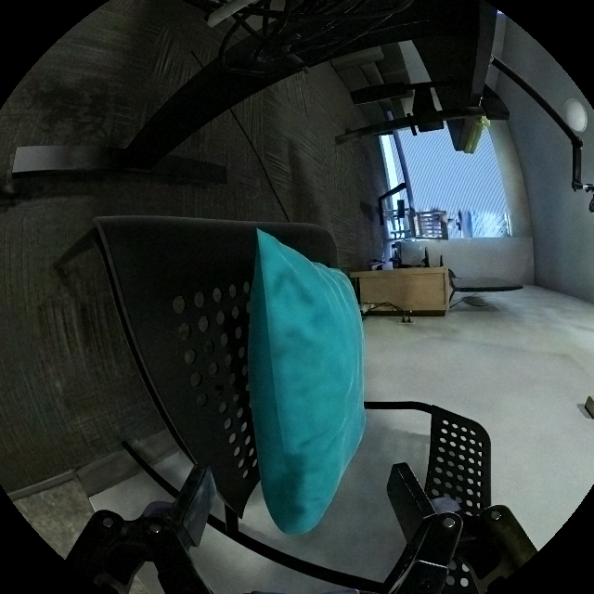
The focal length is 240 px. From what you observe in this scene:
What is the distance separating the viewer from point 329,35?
155 mm

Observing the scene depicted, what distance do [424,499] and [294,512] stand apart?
16.9 cm

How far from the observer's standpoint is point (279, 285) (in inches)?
6.00

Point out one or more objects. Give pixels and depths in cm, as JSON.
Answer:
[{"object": "teal cushion", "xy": [295, 352], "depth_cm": 16.1}, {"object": "black chair", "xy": [146, 281], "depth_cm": 14.7}]

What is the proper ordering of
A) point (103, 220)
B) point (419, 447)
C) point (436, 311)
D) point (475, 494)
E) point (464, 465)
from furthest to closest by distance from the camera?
point (436, 311), point (419, 447), point (464, 465), point (475, 494), point (103, 220)

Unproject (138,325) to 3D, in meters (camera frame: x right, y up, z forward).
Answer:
(-0.110, -0.020, 0.142)

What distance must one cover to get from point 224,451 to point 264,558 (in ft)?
0.789

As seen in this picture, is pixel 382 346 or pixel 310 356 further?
pixel 382 346

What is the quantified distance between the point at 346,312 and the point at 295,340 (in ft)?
0.316

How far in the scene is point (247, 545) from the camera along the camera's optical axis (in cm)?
18.0

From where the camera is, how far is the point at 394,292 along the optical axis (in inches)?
65.67

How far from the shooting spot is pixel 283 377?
6.38 inches

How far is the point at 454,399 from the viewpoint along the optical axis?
58.0 cm

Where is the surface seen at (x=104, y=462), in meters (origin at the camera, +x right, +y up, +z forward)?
(-0.480, -0.413, 0.363)

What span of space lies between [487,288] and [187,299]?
6.310 ft

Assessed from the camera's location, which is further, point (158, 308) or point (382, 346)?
point (382, 346)

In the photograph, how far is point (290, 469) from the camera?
17.2cm

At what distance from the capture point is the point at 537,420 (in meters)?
0.343
